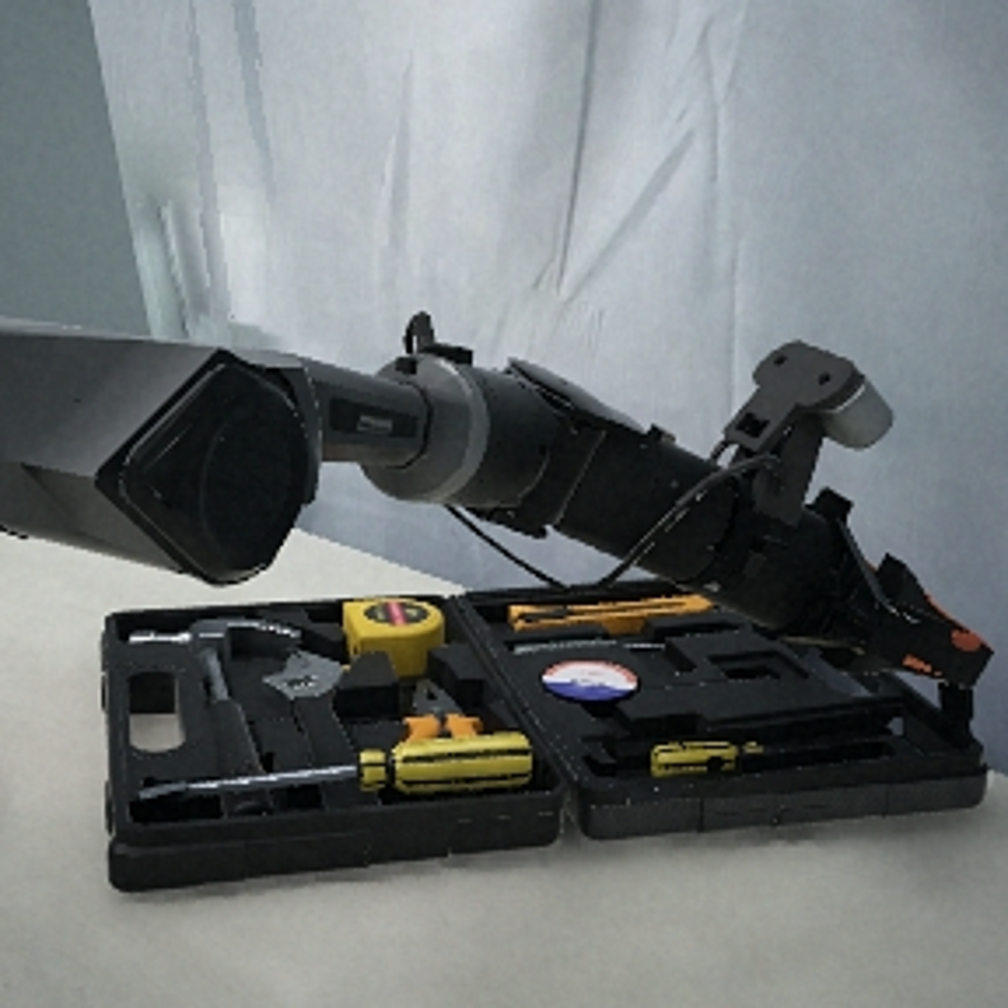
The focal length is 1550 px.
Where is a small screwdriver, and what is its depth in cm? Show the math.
Position in the image: (677, 757)
Opposite edges: (651, 762), (762, 750)
Apparent span = sqrt((762 - 651)^2 + (762 - 750)^2) = 112 px
Physical span ≈ 5.6 cm
Distance from the camera = focal length * physical span / apparent span = 1550 * 5.6 / 112 = 77.5 cm
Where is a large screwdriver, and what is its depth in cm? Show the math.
Position in the image: (453, 757)
Opposite edges: (161, 786), (531, 757)
Apparent span = sqrt((531 - 161)^2 + (786 - 757)^2) = 371 px
Physical span ≈ 16.7 cm
Distance from the camera = focal length * physical span / apparent span = 1550 * 16.7 / 371 = 69.8 cm
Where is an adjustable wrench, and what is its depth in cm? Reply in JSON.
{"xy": [316, 719], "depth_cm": 78.3}
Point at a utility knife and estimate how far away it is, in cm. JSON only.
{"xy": [617, 614], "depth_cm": 91.8}
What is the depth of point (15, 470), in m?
0.39
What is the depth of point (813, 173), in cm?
89.3
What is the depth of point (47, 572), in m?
1.05
